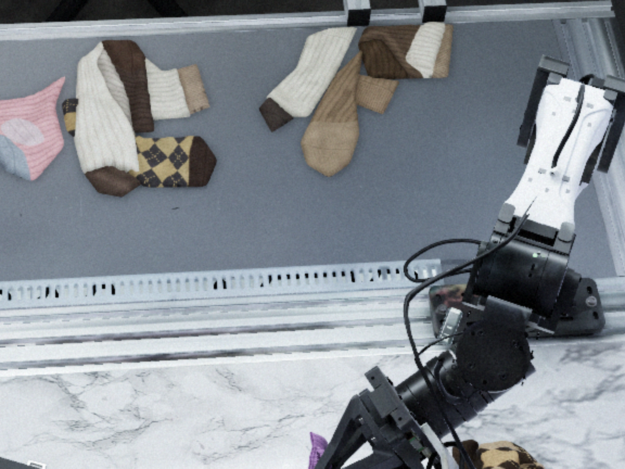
What depth does the camera see the cream sock @ (x=314, y=62) at?
(A) 0.9 meters
(B) 2.0 meters
Answer:
B
What depth does the camera see the point at (x=549, y=267) at?
(A) 0.4 meters
(B) 0.7 meters
(C) 2.3 meters
(D) 1.3 meters
Answer:
D
What depth does the camera see the tan sock @ (x=329, y=142) at?
(A) 4.0 meters
(B) 2.0 meters
Answer:
B
